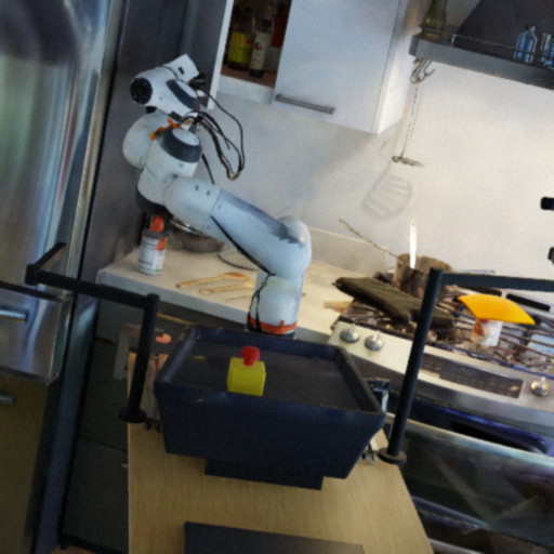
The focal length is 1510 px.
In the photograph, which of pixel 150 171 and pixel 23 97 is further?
pixel 23 97

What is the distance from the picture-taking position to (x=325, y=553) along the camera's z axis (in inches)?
109.04

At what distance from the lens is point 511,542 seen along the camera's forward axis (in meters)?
4.023

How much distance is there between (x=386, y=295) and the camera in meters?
4.209

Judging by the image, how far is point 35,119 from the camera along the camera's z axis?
3915mm

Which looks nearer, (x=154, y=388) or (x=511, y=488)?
(x=154, y=388)

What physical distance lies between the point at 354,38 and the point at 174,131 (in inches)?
36.72

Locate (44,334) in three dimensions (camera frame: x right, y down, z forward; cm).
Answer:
(-62.5, 15.6, 405.2)

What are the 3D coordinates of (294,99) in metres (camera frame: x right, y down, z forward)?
(0.051, -0.505, 4.271)

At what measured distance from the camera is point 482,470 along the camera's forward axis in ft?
13.110

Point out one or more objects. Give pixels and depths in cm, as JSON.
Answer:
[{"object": "dark oven mitts", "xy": [397, 301], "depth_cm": 418.0}, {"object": "tin can", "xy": [152, 262], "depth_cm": 423.4}, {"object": "cabinet door", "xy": [340, 54], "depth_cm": 420.4}]

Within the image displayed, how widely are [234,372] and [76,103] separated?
3.771ft

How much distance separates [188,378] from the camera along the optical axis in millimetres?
3093

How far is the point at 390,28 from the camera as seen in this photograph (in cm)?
414.8

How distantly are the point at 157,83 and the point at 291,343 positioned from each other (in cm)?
82.8

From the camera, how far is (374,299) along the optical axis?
4185mm

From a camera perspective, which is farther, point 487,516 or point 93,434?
point 93,434

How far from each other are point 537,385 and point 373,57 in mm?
1016
